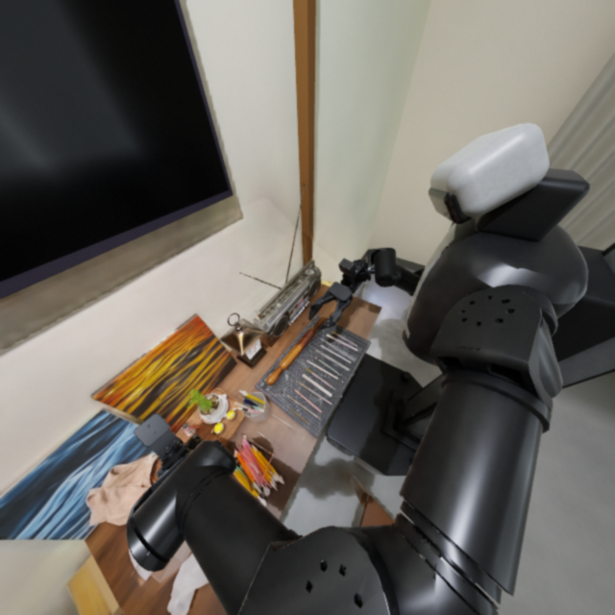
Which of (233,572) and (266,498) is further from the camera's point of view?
(266,498)

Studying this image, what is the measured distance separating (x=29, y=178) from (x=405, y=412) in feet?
4.46

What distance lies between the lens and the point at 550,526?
1.00 metres

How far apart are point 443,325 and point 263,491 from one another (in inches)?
26.59

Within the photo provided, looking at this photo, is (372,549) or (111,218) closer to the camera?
(372,549)

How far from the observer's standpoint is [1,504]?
15.43 inches

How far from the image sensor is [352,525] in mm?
1013

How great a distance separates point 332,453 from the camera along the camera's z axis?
1.21 metres

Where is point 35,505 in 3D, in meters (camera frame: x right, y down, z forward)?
(-0.611, 0.445, 0.428)

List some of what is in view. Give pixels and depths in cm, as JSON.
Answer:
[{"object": "wooden rolling pin", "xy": [307, 339], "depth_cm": 85.7}, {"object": "blue wave canvas painting", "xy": [96, 452], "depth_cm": 49.7}, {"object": "grey boombox radio", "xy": [304, 292], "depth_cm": 95.0}, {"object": "black cutting mat", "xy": [296, 367], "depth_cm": 80.9}, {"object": "bronze lantern", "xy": [251, 356], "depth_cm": 78.8}]

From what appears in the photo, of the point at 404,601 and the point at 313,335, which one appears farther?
the point at 313,335

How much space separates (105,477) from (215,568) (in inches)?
23.28

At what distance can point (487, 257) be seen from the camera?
0.964 ft

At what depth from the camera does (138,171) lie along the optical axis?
36.4 centimetres

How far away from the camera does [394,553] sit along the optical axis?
6.29 inches

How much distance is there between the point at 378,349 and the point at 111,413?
1.65 m

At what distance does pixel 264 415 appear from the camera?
2.122ft

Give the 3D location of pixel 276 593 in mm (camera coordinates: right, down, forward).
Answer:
(-24, 215, 144)
